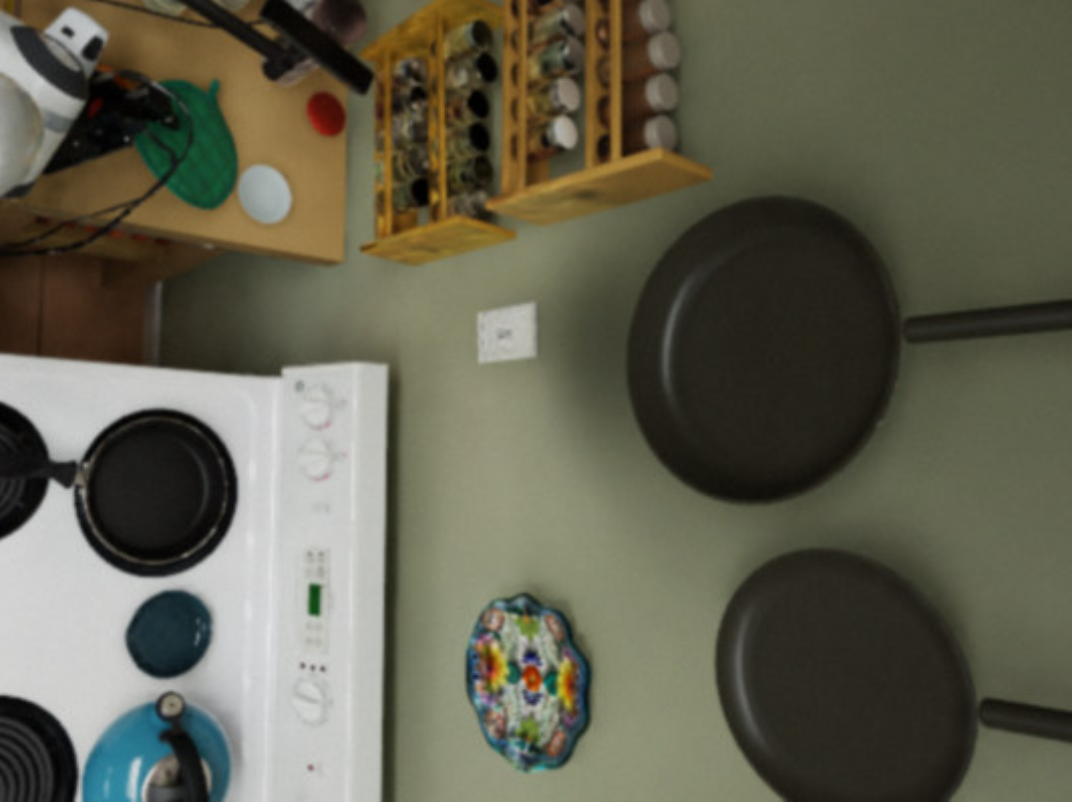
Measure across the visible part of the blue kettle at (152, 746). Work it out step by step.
Physical span ≈ 18.2 cm
Opposite edges: (93, 746), (230, 746)
Span in the image = 230 − 93 = 137 px
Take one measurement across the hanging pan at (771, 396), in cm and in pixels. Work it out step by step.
Physical span ≈ 22.8 cm
Opposite edges: (750, 199), (885, 413)
Span in the image = √((885 − 750)² + (413 − 199)²) = 253 px
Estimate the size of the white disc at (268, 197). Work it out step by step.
Physical span ≈ 9.2 cm
Opposite edges: (243, 173), (285, 214)
Span in the image = √((285 − 243)² + (214 − 173)²) = 59 px
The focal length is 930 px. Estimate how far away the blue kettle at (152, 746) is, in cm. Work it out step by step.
Depth = focal length × physical span ÷ span in the image = 930 × 18.2 ÷ 137 = 123.5 cm
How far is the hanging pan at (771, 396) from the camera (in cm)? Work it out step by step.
Depth = focal length × physical span ÷ span in the image = 930 × 22.8 ÷ 253 = 83.8 cm
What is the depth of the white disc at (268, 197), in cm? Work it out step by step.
Depth = focal length × physical span ÷ span in the image = 930 × 9.2 ÷ 59 = 145.0 cm
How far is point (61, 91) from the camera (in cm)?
101.8
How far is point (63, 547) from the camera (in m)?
1.278
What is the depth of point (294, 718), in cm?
130.4
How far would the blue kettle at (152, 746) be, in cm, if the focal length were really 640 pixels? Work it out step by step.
Depth = focal length × physical span ÷ span in the image = 640 × 18.2 ÷ 137 = 85.0 cm
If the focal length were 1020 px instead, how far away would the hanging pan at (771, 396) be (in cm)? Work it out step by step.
Depth = focal length × physical span ÷ span in the image = 1020 × 22.8 ÷ 253 = 91.9 cm
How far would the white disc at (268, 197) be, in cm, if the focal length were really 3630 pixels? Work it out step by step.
Depth = focal length × physical span ÷ span in the image = 3630 × 9.2 ÷ 59 = 566.0 cm
